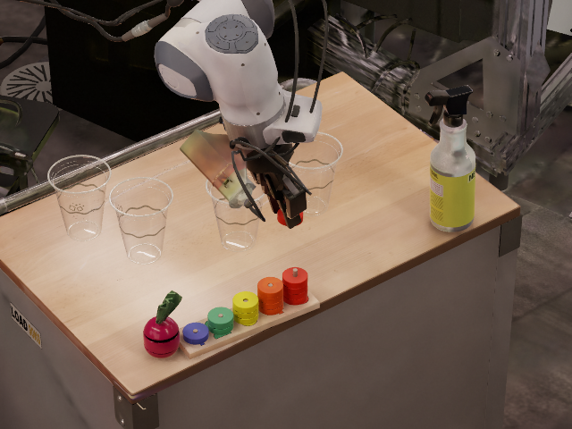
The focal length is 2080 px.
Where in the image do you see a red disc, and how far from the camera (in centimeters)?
(287,281), 295.5 centimeters

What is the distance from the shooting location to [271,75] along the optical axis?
2713 millimetres

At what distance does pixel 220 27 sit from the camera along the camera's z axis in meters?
2.689

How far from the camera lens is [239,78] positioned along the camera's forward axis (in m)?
2.685

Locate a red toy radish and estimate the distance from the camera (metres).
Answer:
(157,332), 2.873 metres

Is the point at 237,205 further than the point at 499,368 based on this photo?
No

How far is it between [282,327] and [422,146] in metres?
0.476

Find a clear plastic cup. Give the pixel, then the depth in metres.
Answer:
(144, 225), 3.006 metres

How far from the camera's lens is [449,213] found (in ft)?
10.155

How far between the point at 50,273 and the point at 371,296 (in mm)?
474

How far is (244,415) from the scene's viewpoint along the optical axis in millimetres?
3027

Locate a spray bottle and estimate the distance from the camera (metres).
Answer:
(457, 174), 3.051 metres

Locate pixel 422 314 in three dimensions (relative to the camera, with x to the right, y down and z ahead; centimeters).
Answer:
(20.8, 15.2, 316.6)

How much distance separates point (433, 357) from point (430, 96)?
46.9 cm

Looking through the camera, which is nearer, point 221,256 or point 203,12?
point 203,12

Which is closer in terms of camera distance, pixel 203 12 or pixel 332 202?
pixel 203 12

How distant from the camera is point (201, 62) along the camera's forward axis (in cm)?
271.3

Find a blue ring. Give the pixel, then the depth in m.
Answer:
(203,334), 2.913 m

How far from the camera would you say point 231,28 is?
2.687 meters

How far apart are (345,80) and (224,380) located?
0.689 metres

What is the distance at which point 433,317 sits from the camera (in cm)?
319.0

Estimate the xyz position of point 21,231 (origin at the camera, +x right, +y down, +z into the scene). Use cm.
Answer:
(-39.9, 2.6, 312.9)
